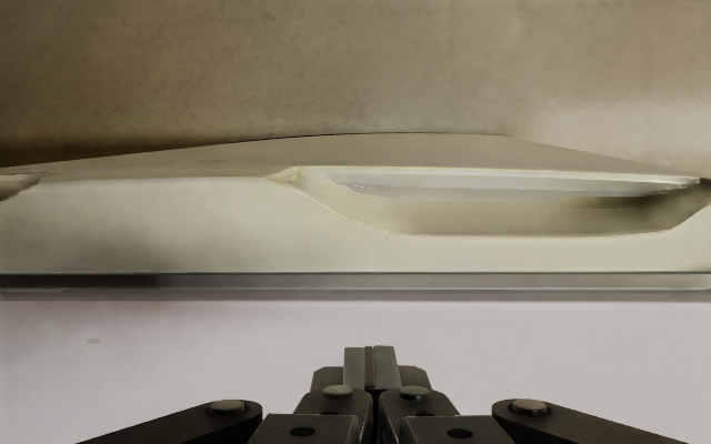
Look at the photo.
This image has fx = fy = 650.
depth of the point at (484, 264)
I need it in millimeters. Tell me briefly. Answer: The point at (484, 264) sits 248 mm from the camera.
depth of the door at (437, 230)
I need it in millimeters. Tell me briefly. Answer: The door at (437, 230) sits 258 mm from the camera.
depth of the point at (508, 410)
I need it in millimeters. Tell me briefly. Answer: The point at (508, 410) sits 105 mm from the camera.
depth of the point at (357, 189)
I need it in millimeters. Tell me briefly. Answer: The point at (357, 189) sits 280 mm from the camera.
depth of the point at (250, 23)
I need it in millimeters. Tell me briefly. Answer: The point at (250, 23) sits 1074 mm from the camera.
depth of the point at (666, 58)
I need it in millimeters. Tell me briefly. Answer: The point at (666, 58) sits 1007 mm from the camera.
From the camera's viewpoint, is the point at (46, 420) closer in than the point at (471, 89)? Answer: Yes
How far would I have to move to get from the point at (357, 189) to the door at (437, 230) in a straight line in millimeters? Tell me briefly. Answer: The estimated distance from the door at (437, 230) to the point at (357, 189) is 42 mm.
